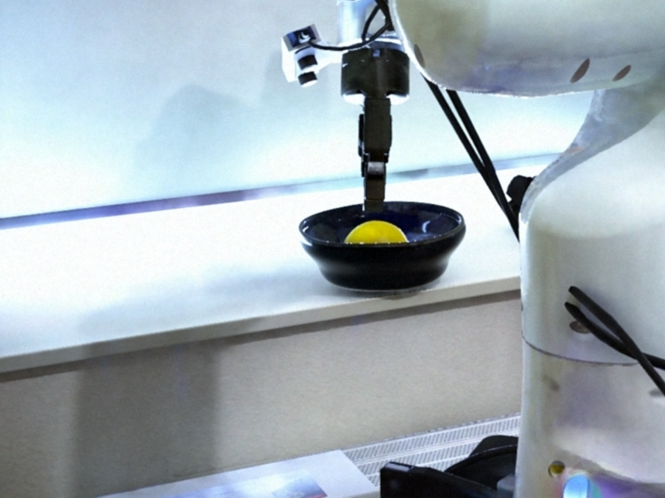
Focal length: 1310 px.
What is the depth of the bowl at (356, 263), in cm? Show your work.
True span ≈ 16.8 cm
Opposite edges: (301, 245), (459, 245)
Span in the image = 459 - 301 = 158 px
Distance = focal length * true span / span in the image = 1310 * 16.8 / 158 = 139.3 cm
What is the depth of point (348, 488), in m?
1.316
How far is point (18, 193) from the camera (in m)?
1.608
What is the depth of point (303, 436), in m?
1.402
